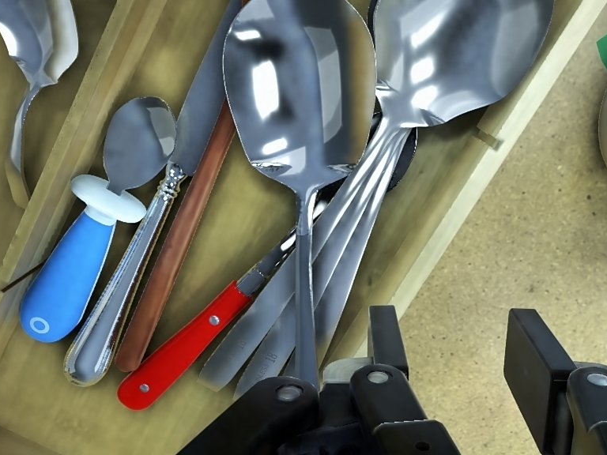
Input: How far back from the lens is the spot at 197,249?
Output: 28.2 cm
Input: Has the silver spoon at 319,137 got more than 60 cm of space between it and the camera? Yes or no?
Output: No
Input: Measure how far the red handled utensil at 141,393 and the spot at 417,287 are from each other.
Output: 14.5 cm
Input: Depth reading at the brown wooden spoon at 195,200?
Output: 26.3 cm
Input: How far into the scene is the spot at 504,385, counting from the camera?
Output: 42.4 cm
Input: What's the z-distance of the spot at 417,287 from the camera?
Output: 24.2 cm
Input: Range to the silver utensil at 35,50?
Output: 24.6 cm
